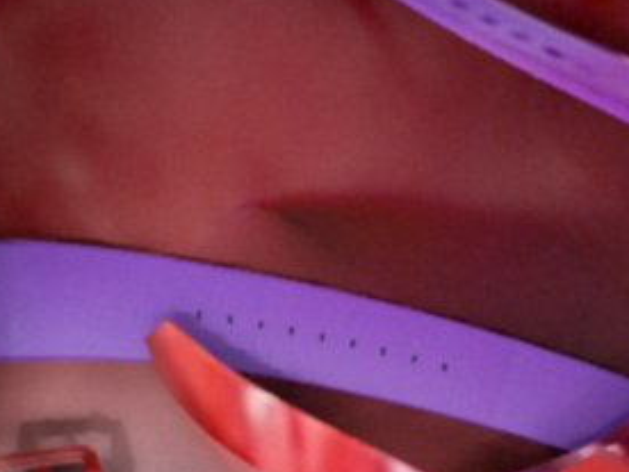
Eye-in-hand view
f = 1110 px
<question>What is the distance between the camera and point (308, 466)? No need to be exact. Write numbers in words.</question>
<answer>seven inches</answer>
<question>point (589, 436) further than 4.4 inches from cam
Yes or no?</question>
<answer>yes</answer>
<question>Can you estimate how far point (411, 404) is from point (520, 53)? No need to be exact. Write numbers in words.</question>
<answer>three inches</answer>
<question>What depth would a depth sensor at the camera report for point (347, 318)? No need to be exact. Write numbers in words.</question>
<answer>eight inches</answer>
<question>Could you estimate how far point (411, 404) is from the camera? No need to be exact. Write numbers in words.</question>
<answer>eight inches</answer>
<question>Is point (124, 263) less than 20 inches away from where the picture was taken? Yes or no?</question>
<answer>yes</answer>
